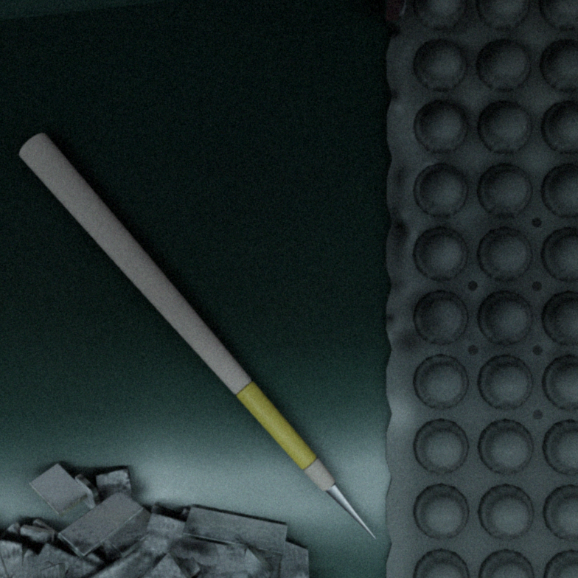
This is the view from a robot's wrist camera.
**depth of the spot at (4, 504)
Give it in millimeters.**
Roughly 194 millimeters.

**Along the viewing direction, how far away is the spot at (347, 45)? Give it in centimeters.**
Roughly 20.5 centimeters from the viewpoint.

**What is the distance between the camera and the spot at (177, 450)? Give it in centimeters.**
About 19.4 centimeters from the camera.

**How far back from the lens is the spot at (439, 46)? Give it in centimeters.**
Roughly 19.7 centimeters.

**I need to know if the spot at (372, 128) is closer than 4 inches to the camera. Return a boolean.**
False

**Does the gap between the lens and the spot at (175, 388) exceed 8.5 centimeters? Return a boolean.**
True

